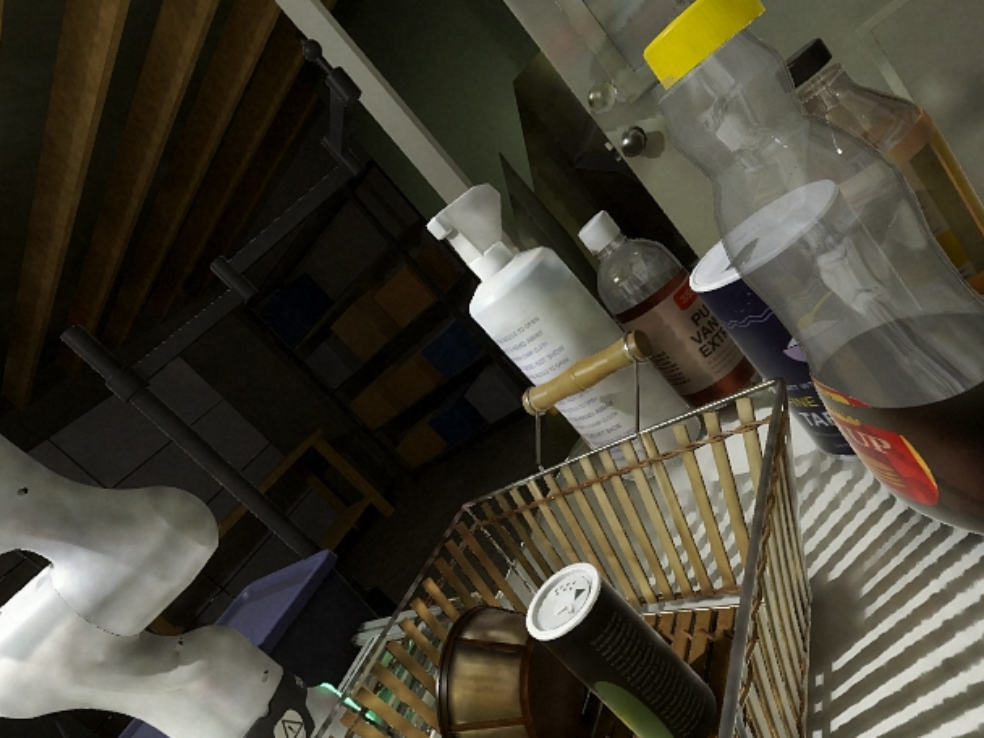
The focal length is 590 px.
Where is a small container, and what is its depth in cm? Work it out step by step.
Pixel: (557, 610)
Edge pixels: (594, 693), (655, 632)
Apparent size = √((655 − 594)² + (693 − 632)²) = 86 px
Actual size ≈ 3.9 cm
Distance = focal length × actual size / apparent size = 590 × 3.9 / 86 = 26.8 cm
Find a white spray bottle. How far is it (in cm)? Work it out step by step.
Pixel: (521, 301)
Edge pixels: (477, 321), (555, 253)
Apparent size = √((555 − 477)² + (321 − 253)²) = 103 px
Actual size ≈ 7.9 cm
Distance = focal length × actual size / apparent size = 590 × 7.9 / 103 = 45.3 cm
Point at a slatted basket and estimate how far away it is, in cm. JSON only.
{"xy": [785, 606], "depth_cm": 25.0}
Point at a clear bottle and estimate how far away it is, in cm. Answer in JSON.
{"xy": [937, 392], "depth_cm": 21.5}
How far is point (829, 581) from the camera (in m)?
0.290
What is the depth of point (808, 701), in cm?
25.2
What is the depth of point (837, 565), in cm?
29.4
